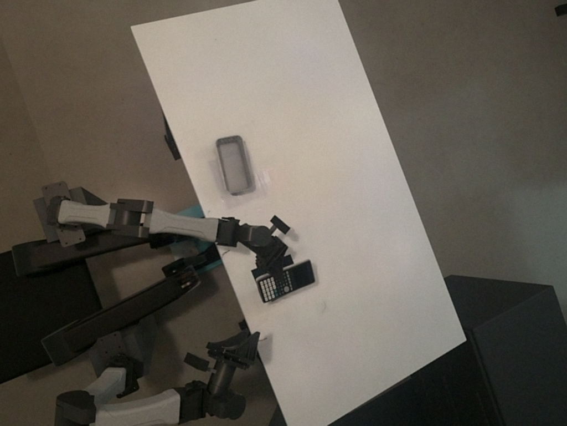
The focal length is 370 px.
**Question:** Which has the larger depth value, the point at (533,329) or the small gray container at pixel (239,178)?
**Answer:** Looks like the point at (533,329).

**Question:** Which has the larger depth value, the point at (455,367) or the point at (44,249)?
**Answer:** Looks like the point at (455,367).

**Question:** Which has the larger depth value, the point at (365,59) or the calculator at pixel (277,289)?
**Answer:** Looks like the point at (365,59).

